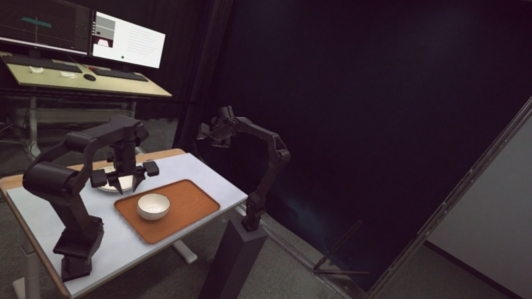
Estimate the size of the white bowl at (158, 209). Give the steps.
Real size: about 11.8 cm
Opposite edges: (137, 206), (169, 206)
Size in the image = 169 - 137 = 32 px
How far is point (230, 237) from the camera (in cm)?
104.3
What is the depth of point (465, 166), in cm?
133.1
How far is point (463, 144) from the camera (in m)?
1.33
